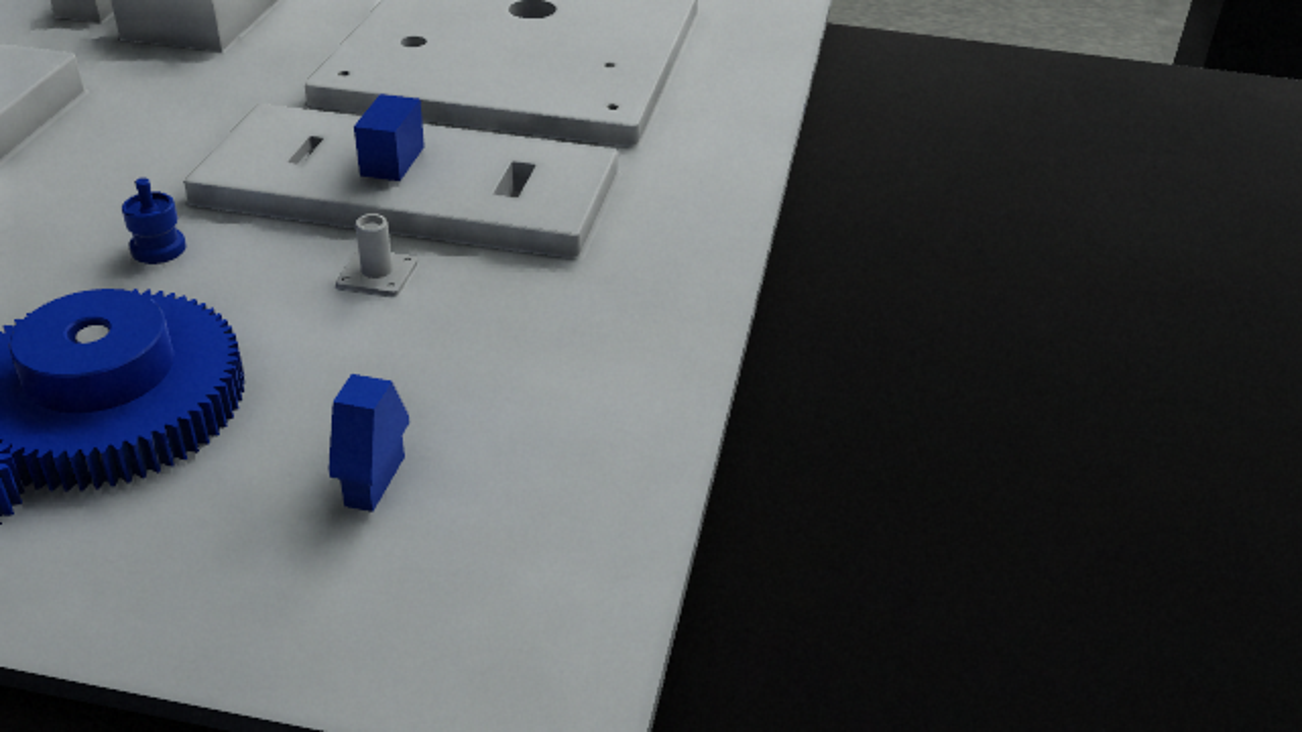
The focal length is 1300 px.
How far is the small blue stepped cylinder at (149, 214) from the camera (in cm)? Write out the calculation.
Real size ≈ 2.4 cm
Edge pixels: (140, 177), (162, 263)
Size in the image = √((162 − 140)² + (263 − 177)²) = 89 px
Distance = focal length × real size ÷ size in the image = 1300 × 2.4 ÷ 89 = 35.1 cm
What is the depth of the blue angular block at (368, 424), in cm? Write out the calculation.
Real size ≈ 2.9 cm
Edge pixels: (358, 510), (374, 378)
Size in the image = √((374 − 358)² + (510 − 378)²) = 133 px
Distance = focal length × real size ÷ size in the image = 1300 × 2.9 ÷ 133 = 28.3 cm
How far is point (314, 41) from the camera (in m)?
0.464
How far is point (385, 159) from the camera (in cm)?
36.9
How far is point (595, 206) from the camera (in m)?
0.371
